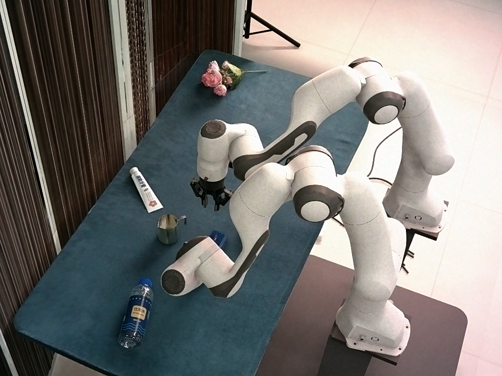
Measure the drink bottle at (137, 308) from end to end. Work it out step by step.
Physical span ≈ 19.5 cm
Edges: (128, 348), (144, 283)
Span in pixels = √((144 - 128)² + (348 - 283)²) = 67 px
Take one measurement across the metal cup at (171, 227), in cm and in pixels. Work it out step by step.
Physical span ≈ 9.2 cm
Edges: (170, 243), (172, 215)
Span in pixels = √((172 - 170)² + (243 - 215)²) = 28 px
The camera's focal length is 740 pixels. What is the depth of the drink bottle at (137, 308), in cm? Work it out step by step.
Distance = focal length · physical span / span in pixels = 740 · 19.5 / 67 = 215.4 cm
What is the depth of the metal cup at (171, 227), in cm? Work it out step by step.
Distance = focal length · physical span / span in pixels = 740 · 9.2 / 28 = 243.1 cm
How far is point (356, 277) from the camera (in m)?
1.909
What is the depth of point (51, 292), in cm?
223.5
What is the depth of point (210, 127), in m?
2.017
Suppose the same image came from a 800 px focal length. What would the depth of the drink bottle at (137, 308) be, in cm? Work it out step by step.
Distance = focal length · physical span / span in pixels = 800 · 19.5 / 67 = 232.8 cm
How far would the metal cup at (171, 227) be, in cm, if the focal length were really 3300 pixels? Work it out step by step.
Distance = focal length · physical span / span in pixels = 3300 · 9.2 / 28 = 1084.3 cm
